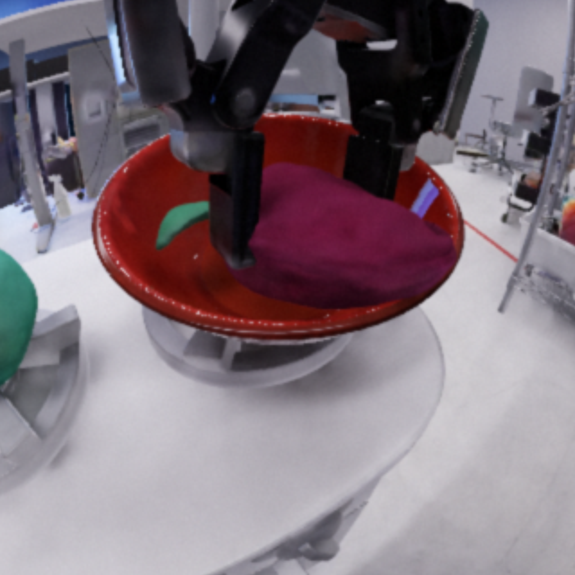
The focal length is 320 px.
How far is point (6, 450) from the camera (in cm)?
6.7
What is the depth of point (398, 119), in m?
0.095
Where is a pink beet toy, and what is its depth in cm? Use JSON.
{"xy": [371, 257], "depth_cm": 7.4}
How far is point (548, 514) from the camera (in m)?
0.366
